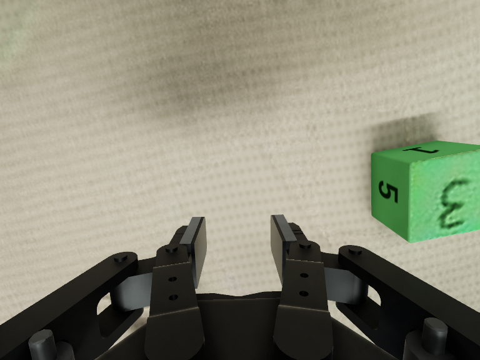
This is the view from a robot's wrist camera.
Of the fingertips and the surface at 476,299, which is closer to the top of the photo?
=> The fingertips are closer to the top edge than the surface at 476,299.
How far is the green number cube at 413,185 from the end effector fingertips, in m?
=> Something like 0.151 meters.
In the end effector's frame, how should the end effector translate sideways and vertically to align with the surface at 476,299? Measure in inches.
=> To line the gripper up with the surface at 476,299 in its own frame, it should move 10.6 inches to the right and 5.3 inches down.
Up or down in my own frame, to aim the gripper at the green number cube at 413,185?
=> In the gripper frame, the vertical direction toward the green number cube at 413,185 is up.
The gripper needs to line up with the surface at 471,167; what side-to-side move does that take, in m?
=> Something like 0.179 meters to the right.
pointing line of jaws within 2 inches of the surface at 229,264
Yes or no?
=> no
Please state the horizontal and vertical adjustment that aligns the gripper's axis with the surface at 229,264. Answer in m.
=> The sideways and vertical offset from the gripper's axis to the surface at 229,264 is 0.009 meters to the left and 0.091 meters down.
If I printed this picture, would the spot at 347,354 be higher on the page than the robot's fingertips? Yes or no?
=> No.
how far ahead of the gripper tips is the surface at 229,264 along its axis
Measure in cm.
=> About 12.9 centimeters, forward only.
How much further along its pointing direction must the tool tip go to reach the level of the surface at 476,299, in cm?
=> It's 12.9 centimeters.
